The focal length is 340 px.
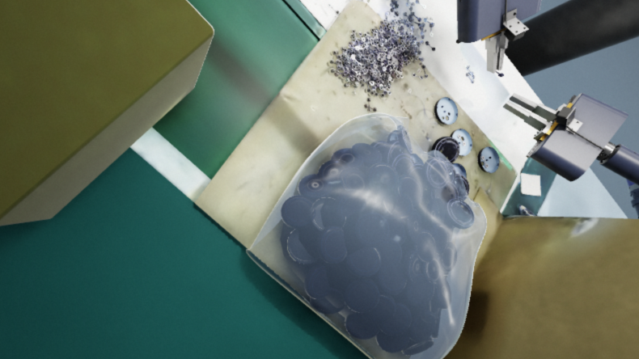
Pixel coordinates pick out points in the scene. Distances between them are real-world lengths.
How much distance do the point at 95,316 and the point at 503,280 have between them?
77.8cm

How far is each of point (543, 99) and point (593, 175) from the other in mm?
1452

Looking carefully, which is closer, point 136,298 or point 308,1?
point 136,298

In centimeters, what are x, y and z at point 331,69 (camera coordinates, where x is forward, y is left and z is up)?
(70.0, -1.9, 22.5)

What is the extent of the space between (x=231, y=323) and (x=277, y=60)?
500 mm

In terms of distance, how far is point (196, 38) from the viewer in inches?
14.37

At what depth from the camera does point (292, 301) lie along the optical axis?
25.03 inches

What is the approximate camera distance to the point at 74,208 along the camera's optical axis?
18.93 inches

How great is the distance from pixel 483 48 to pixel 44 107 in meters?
0.969

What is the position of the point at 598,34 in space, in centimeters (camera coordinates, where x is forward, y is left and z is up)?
(94.3, -69.7, 36.9)

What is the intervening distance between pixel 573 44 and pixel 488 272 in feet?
2.201

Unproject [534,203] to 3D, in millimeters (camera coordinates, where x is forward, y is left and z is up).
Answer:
(978, -562, -62)

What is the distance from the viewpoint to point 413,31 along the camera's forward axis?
2.708ft

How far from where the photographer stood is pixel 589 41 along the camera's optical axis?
0.969 metres

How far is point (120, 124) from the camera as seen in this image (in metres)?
0.355

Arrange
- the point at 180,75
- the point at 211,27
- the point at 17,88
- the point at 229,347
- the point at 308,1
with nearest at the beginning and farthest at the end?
the point at 17,88
the point at 211,27
the point at 180,75
the point at 229,347
the point at 308,1

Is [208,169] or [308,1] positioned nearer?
[208,169]

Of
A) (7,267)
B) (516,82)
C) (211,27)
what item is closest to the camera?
(211,27)

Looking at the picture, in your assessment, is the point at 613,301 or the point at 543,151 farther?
the point at 543,151

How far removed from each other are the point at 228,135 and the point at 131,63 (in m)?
0.283

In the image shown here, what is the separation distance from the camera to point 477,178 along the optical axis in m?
0.875

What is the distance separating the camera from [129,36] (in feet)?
1.091

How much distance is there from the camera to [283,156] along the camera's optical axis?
0.641 meters
